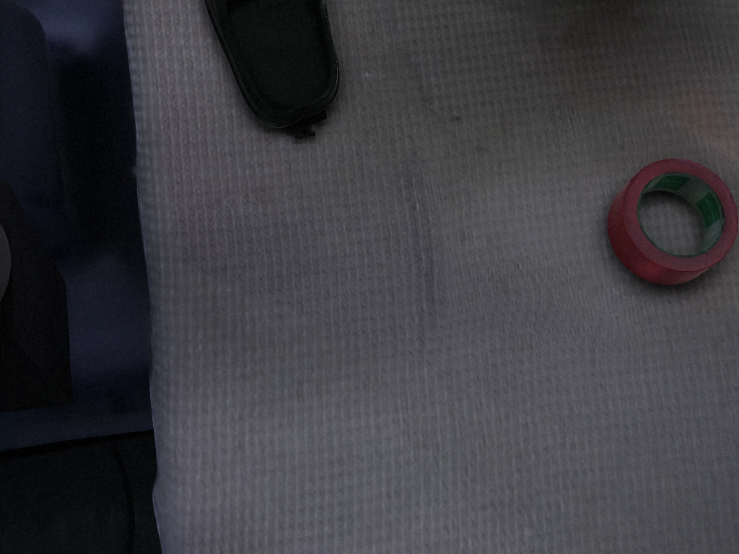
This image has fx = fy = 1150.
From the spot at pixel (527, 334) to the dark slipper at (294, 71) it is 30.8 centimeters.
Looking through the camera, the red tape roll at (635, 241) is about 97.5 centimeters away.
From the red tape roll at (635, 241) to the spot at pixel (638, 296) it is 6.0 centimeters.
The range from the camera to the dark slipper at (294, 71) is 101.2 centimeters.
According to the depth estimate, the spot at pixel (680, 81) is 106.8 centimeters from the camera.
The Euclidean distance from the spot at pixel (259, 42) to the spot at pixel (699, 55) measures 41.2 centimeters.
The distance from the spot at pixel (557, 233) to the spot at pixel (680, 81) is 19.6 centimeters.
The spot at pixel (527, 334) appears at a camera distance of 98.9 centimeters.
